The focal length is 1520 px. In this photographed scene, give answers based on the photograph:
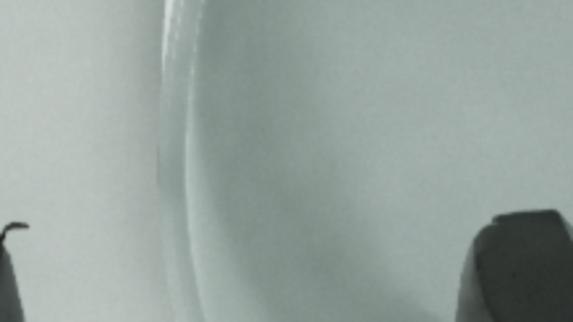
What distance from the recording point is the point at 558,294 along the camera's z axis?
0.264 ft

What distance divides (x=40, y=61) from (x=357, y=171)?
36mm

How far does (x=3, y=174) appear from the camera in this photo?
0.14 metres

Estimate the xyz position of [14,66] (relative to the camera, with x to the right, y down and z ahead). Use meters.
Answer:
(-0.023, -0.008, 0.129)

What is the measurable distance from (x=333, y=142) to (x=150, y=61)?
21 mm

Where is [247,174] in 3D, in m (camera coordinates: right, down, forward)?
(-0.004, 0.001, 0.144)

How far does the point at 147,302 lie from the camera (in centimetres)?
15.5

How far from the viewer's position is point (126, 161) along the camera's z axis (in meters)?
0.14

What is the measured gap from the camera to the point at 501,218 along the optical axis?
0.09 meters

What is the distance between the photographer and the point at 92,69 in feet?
0.44

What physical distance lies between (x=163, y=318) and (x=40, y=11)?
0.04m

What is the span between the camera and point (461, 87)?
0.15m

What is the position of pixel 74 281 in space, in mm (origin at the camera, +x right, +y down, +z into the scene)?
(-21, 12, 149)

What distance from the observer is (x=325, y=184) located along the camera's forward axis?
0.492 ft

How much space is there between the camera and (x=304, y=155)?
0.479 ft
